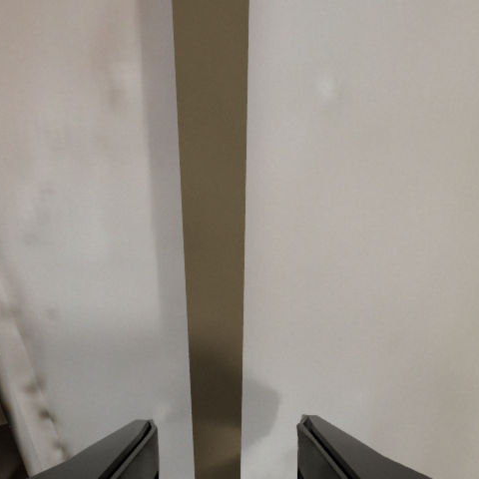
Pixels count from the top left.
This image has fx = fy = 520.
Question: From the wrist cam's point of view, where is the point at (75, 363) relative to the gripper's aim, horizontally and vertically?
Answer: 0.036 m to the left, then 0.017 m up

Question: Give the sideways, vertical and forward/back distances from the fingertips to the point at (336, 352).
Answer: 0.024 m to the right, then 0.019 m up, then 0.009 m forward

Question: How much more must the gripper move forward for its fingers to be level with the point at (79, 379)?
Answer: 0.011 m

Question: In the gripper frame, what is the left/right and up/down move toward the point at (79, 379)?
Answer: 0.036 m to the left, then 0.012 m up

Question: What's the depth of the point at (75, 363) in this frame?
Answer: 0.120 m

